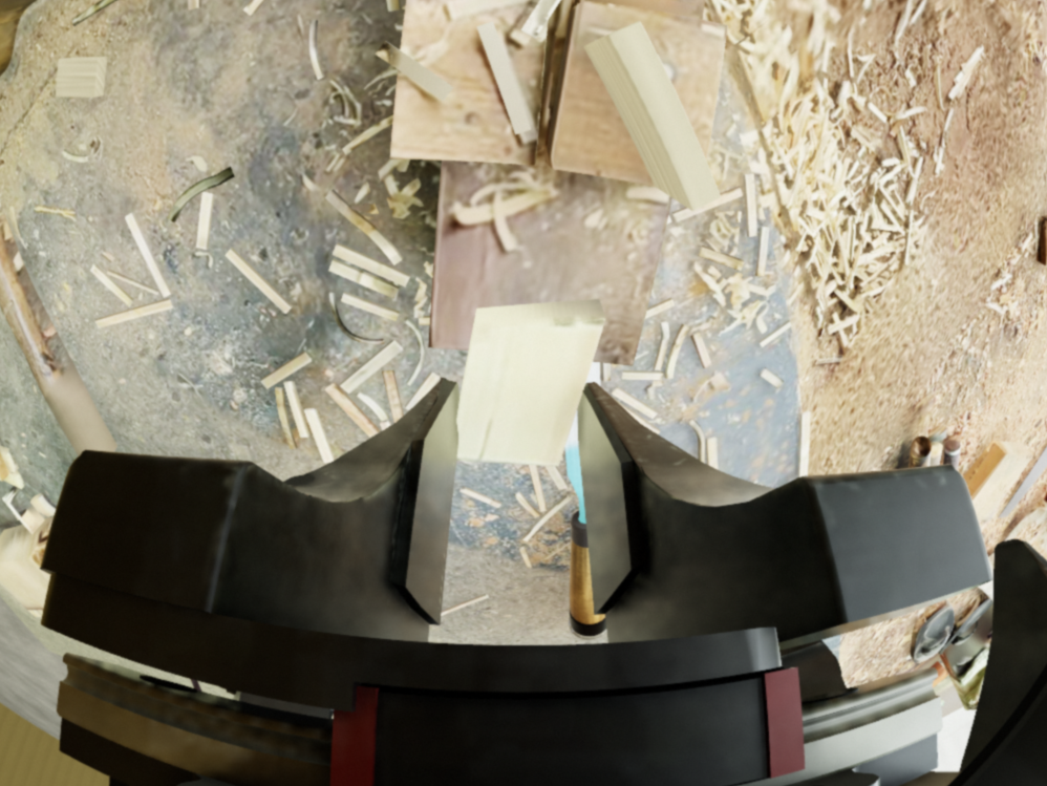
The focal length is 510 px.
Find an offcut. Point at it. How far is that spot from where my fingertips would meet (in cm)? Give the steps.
Where the fingertips would meet: at (516, 378), depth ≈ 14.4 cm
Offcut: at (515, 384), depth ≈ 13.9 cm
Forward = object depth − fingertip depth = 13.9 − 14.4 = -0.5 cm
Right of the fingertips ≈ 0.0 cm
Down from the fingertips ≈ 0.2 cm
Straight-line distance = √(forward² + right² + down²) = √((-0.5)² + 0.0² + 0.2²) = 0.5 cm
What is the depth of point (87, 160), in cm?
21.7
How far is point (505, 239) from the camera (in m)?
0.162
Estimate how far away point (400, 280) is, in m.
0.277
